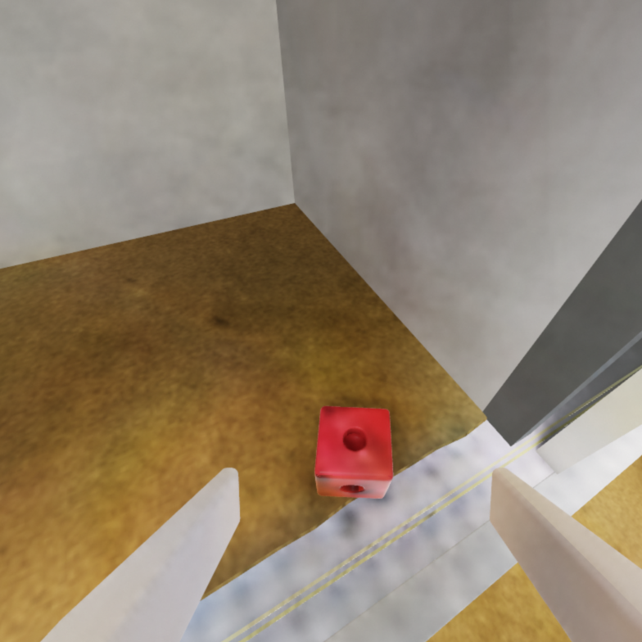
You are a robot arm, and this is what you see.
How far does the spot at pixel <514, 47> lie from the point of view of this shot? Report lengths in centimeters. 11.3 cm.
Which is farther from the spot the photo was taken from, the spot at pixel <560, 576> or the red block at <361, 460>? The red block at <361, 460>.
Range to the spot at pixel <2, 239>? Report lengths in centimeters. 28.2 cm.
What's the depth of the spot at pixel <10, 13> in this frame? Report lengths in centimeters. 21.9 cm.
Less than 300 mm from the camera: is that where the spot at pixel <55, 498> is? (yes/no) Yes.
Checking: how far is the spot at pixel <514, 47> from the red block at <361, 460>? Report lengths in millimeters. 164 mm.
